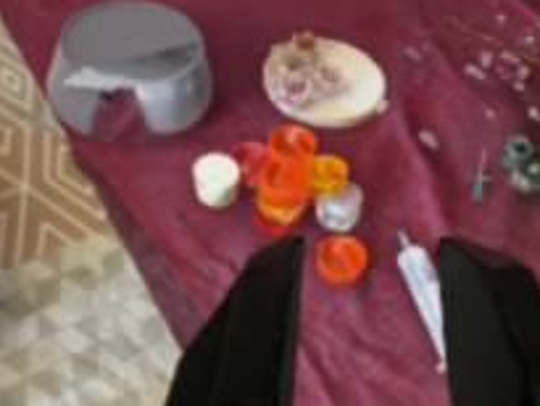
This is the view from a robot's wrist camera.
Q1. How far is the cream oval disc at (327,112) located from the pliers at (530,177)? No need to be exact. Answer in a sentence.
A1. The pliers at (530,177) lies at a distance from the cream oval disc at (327,112) of about 0.15 m.

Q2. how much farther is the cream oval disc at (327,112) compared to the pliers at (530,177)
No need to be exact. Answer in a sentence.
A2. The range offset of the cream oval disc at (327,112) beyond the pliers at (530,177) is 0.05 m.

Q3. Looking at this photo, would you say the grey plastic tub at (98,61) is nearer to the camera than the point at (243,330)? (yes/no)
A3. No.

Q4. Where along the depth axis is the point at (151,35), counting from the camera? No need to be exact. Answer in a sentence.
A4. The depth of the point at (151,35) is 0.38 m.

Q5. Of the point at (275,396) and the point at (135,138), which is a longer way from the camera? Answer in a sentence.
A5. Of the point at (275,396) and the point at (135,138), the camera is farther from the point at (135,138).

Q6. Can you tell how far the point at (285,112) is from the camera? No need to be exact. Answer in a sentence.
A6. Measured from the camera, the point at (285,112) is 0.40 m away.

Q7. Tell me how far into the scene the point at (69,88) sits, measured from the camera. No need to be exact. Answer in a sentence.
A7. Seen from the camera, the point at (69,88) lies at a depth of 0.36 m.

